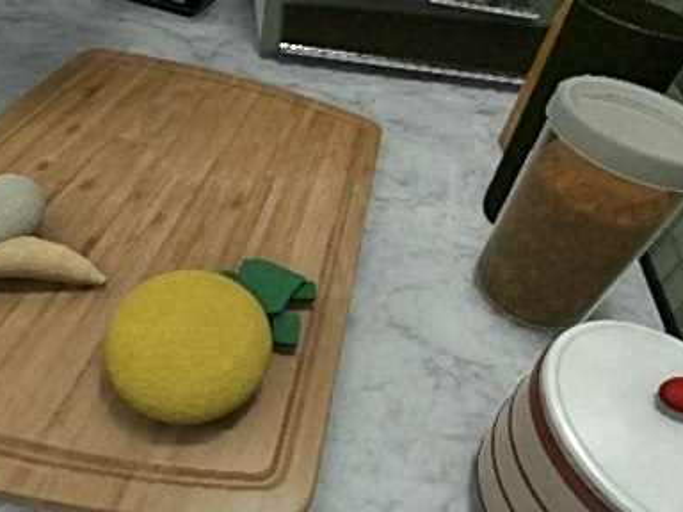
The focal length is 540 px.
farther from camera (the plush toy at (4,214) vs the point at (333,246)) - The point at (333,246)
greater camera distance (the point at (244,120), the clear container at (580,221)) - The point at (244,120)
line length the point at (297,422) to the clear container at (580,221) - 19.7 cm
estimated depth of the point at (322,246) - 38.3 cm
the yellow plush fruit at (205,333) camera distance - 25.7 cm
